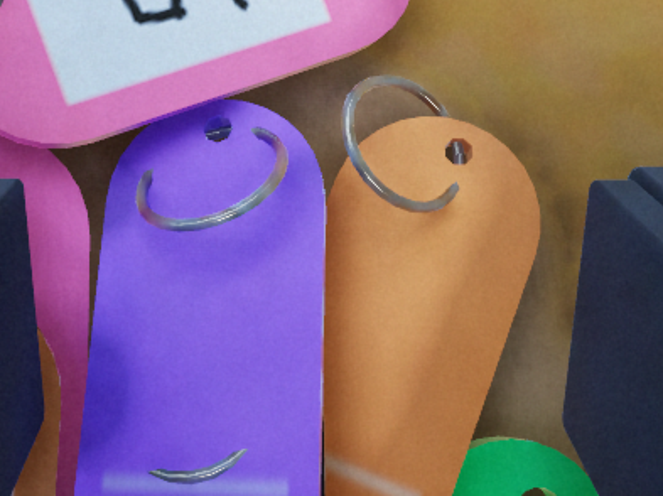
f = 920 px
**Estimate the gripper-frame move that brings the fingertips to the surface at (86, 0). In mm, please.**
left: 20 mm, up: 22 mm, forward: 18 mm

**Estimate the gripper-frame move that brings the fingertips to the surface at (549, 491). In mm, please.**
right: 26 mm, down: 25 mm, forward: 9 mm

**Estimate the gripper-frame move that brings the fingertips to the surface at (252, 135). In mm, please.**
left: 5 mm, up: 10 mm, forward: 17 mm

